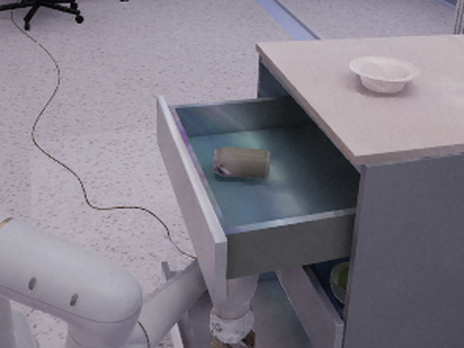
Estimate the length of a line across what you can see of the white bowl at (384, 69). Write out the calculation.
Real span ≈ 13.5 cm
Edges: (358, 74), (420, 74)
Span in the image = 420 − 358 = 62 px
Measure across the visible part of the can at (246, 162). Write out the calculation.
Real span ≈ 12.2 cm
Edges: (213, 160), (269, 164)
Span in the image = √((269 − 213)² + (164 − 160)²) = 56 px
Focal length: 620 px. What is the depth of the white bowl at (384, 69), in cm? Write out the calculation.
Depth = focal length × real span / span in the image = 620 × 13.5 / 62 = 135.0 cm
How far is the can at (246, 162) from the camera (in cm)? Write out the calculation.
Depth = focal length × real span / span in the image = 620 × 12.2 / 56 = 135.1 cm
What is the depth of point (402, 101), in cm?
127.8
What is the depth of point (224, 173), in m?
1.338
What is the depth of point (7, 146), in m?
2.701
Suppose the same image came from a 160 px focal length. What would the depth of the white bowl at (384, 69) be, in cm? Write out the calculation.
Depth = focal length × real span / span in the image = 160 × 13.5 / 62 = 34.8 cm
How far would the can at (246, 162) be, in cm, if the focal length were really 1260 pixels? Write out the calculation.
Depth = focal length × real span / span in the image = 1260 × 12.2 / 56 = 274.5 cm
